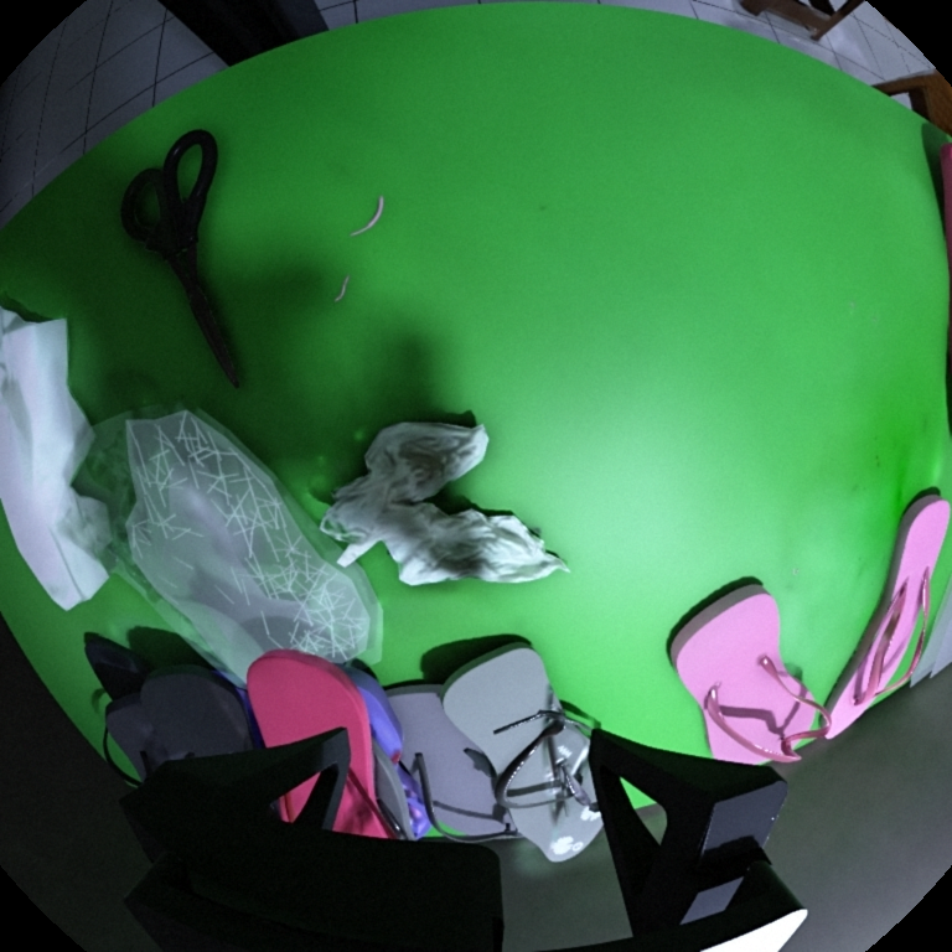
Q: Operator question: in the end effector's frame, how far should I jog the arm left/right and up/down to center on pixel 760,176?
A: right 13.8 centimetres; up 23.6 centimetres
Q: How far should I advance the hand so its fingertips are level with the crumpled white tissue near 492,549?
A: 5.2 centimetres
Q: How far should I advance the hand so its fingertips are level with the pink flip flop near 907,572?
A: 7.3 centimetres
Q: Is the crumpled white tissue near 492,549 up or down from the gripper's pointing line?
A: up
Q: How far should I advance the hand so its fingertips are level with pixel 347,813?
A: 5.5 centimetres
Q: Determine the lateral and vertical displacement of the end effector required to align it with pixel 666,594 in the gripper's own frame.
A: right 10.3 centimetres; up 3.1 centimetres
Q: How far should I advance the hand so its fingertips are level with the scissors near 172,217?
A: 0.7 centimetres
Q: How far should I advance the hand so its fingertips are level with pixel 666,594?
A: 7.9 centimetres
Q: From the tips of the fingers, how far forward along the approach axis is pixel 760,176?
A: 0.7 centimetres
